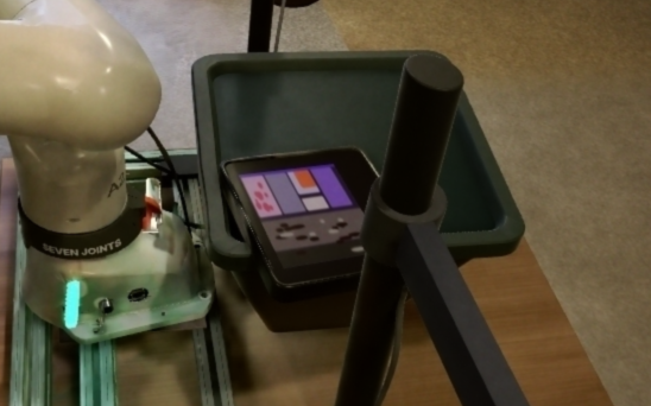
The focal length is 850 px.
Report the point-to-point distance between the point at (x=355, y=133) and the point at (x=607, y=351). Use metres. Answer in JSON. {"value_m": 1.310}
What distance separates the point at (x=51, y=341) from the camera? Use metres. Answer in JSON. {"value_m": 1.001}
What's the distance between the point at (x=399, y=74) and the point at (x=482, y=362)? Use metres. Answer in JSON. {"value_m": 0.673}
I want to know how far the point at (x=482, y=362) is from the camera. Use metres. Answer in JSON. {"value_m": 0.461}
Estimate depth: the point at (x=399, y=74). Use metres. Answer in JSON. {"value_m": 1.086}
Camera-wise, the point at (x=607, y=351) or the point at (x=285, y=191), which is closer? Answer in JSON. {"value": "point at (x=285, y=191)"}
